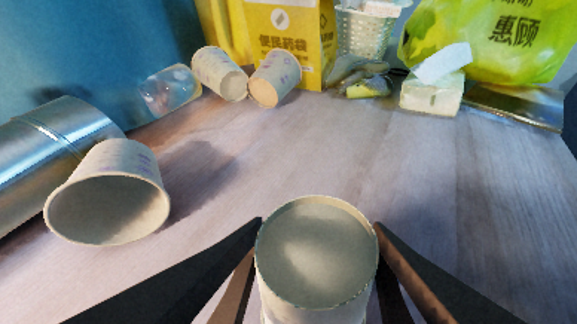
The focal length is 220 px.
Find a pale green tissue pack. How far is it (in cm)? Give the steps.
Location: (434, 75)
Edges: (425, 112), (444, 47)
Size in the image = sqrt((444 - 425)**2 + (112 - 47)**2) = 68 px
Real size ~ 10.3 cm
Distance from the camera = focal length * real size / size in the image = 220 * 10.3 / 68 = 33.3 cm
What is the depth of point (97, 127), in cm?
23.3
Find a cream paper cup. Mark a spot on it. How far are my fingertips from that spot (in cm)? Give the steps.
Where the fingertips would meet: pixel (317, 230), depth ~ 11.5 cm
Cream paper cup: pixel (314, 260), depth ~ 10.0 cm
Ahead = object depth - fingertip depth = 10.0 - 11.5 = -1.5 cm
Right of the fingertips ~ -0.1 cm
Down from the fingertips ~ 1.0 cm
Distance = sqrt(ahead**2 + right**2 + down**2) = sqrt((-1.5)**2 + (-0.1)**2 + 1.0**2) = 1.8 cm
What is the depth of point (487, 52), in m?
0.402
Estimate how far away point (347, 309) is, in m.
0.085
